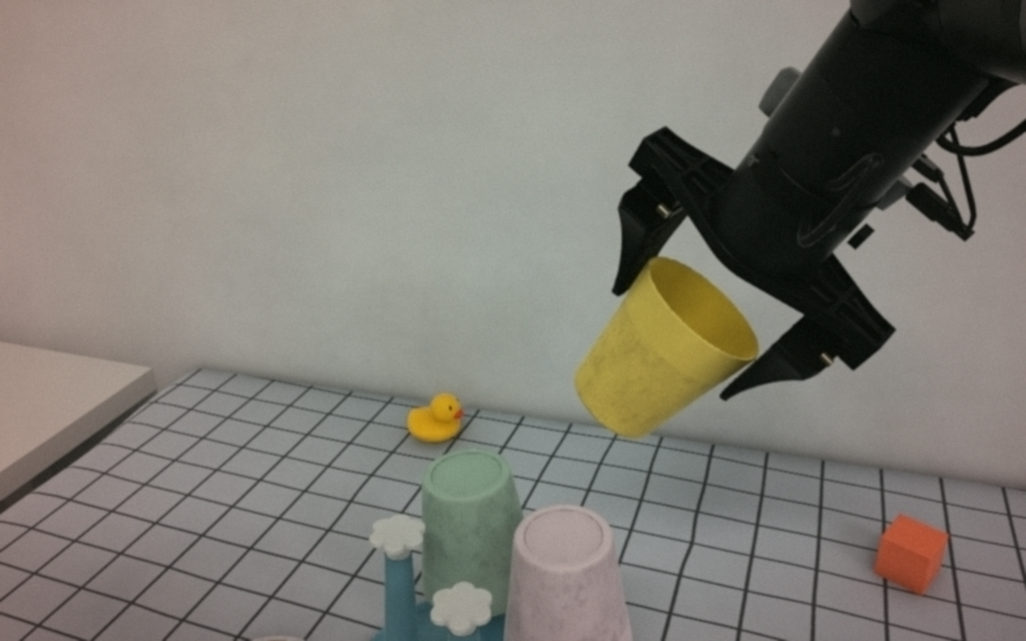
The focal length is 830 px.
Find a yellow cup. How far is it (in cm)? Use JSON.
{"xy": [633, 391], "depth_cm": 43.7}
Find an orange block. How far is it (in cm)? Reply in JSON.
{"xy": [909, 543], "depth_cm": 59.2}
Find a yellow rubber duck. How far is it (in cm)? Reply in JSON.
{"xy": [423, 421], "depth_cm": 78.0}
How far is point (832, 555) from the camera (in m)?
0.633
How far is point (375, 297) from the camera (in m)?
0.819
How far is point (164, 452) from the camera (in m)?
0.780
